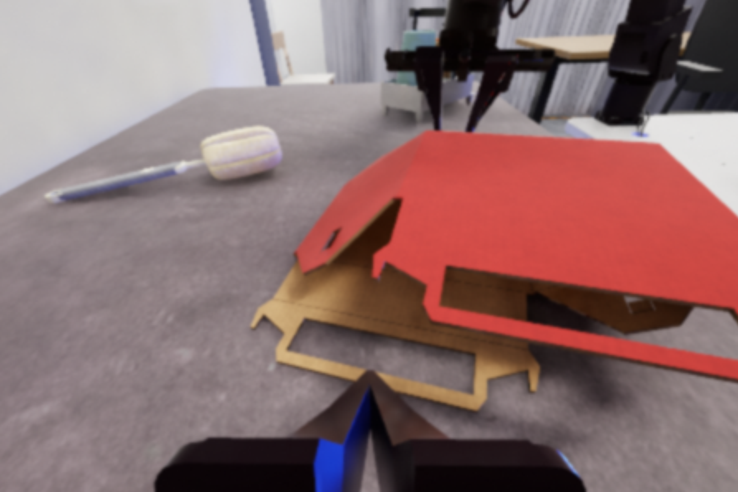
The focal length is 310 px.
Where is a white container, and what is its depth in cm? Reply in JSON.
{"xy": [406, 103], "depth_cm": 57.3}
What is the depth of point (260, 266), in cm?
27.7
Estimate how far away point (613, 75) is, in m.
0.53
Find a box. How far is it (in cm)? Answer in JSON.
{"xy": [446, 218], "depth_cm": 19.1}
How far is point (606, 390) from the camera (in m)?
0.18
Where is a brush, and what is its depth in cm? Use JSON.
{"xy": [240, 160], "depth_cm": 39.3}
